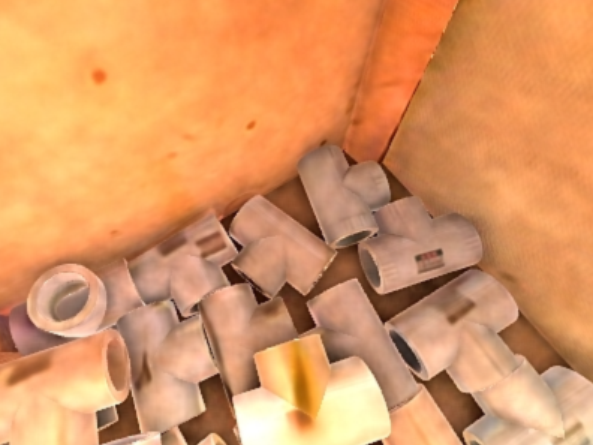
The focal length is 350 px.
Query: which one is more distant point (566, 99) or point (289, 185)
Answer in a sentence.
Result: When point (566, 99) and point (289, 185) are compared by camera distance, the farther is point (289, 185).
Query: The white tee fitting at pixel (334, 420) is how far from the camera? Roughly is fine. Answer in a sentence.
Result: The estimated depth of the white tee fitting at pixel (334, 420) from the camera is 15 centimeters.
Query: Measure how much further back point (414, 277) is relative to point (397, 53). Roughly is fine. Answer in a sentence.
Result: Compared with point (397, 53), point (414, 277) is farther from the lens by 4 centimeters.
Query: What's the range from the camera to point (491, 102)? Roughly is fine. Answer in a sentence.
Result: Point (491, 102) is at a depth of 16 centimeters.
